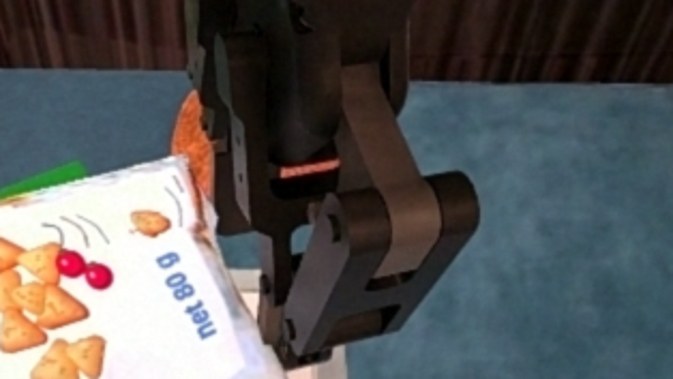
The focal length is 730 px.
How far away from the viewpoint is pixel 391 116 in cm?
13.3

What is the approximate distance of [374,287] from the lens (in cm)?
13.9

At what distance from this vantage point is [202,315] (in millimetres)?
197

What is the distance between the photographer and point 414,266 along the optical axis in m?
0.134

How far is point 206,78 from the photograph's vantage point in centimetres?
18.7

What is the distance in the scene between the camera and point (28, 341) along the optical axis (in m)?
0.182

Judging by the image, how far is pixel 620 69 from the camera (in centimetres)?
85.5

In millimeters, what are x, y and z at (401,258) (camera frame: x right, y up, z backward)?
(11, -12, -128)

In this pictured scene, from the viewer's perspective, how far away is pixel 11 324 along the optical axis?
187 millimetres

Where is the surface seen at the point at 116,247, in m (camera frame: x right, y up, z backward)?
(-0.065, -0.017, -0.209)

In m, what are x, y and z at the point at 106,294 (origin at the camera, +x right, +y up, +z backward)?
(-0.064, -0.029, -0.197)

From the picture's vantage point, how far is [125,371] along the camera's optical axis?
18.6cm
